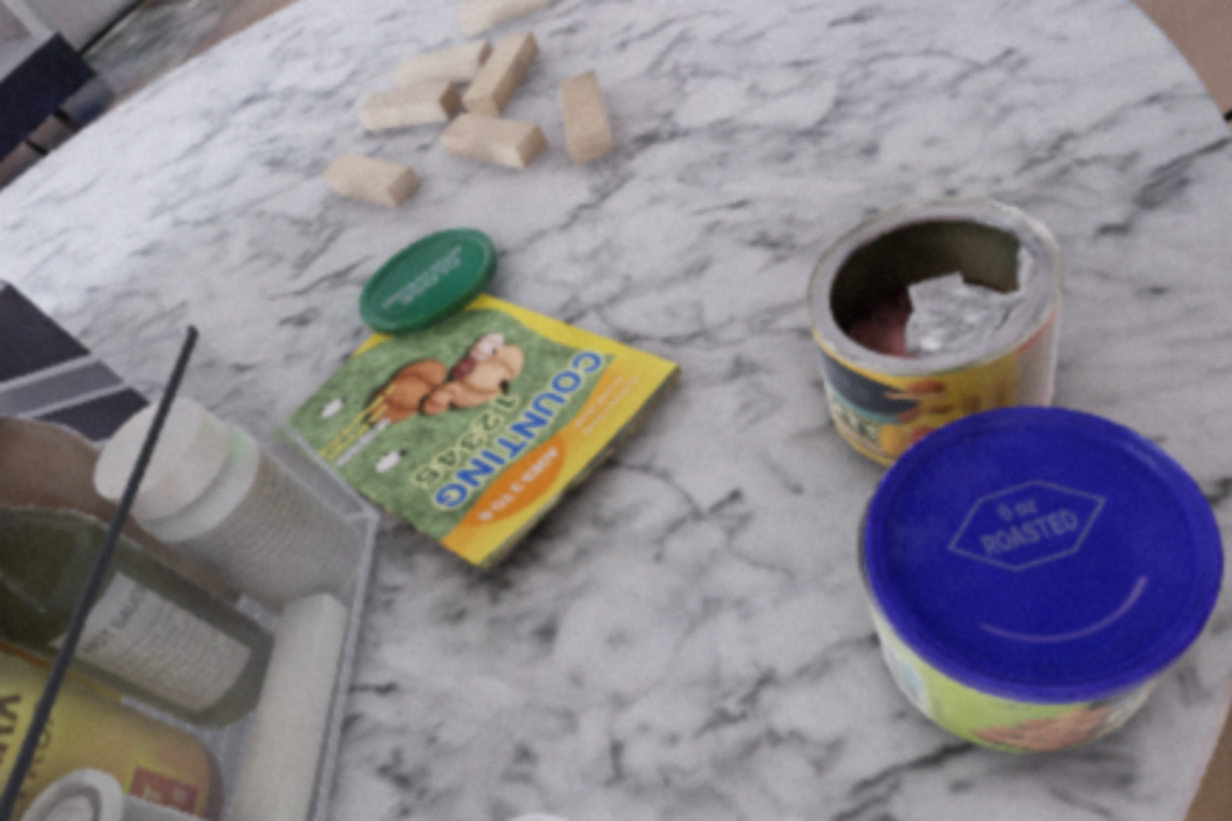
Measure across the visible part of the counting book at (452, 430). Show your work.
Physical size ≈ 12.7 cm
Edges: (379, 504), (561, 323)
Size in pixels = √((561 - 379)² + (504 - 323)²) = 257 px
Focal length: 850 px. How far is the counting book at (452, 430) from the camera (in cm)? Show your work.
Distance = focal length × physical size / size in pixels = 850 × 12.7 / 257 = 42.0 cm
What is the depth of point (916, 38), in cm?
47.9
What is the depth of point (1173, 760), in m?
0.24
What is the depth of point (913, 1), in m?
0.50
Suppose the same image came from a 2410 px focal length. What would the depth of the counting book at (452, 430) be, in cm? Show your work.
Distance = focal length × physical size / size in pixels = 2410 × 12.7 / 257 = 119.1 cm
